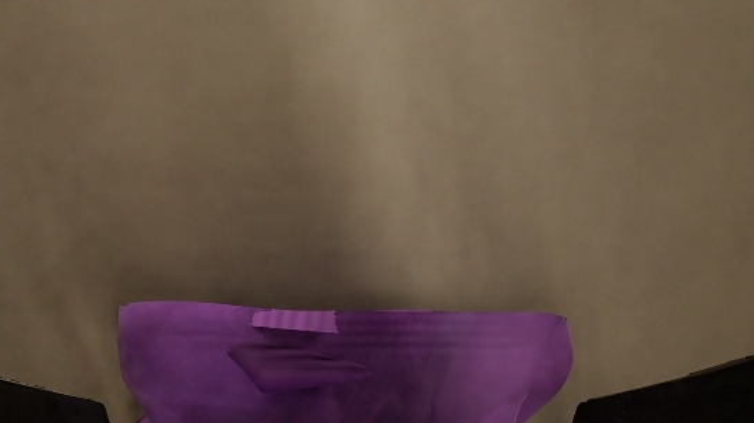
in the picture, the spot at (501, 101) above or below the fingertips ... above
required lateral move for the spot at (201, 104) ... left
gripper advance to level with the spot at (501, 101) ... 16mm
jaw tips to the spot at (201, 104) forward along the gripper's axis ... 16mm
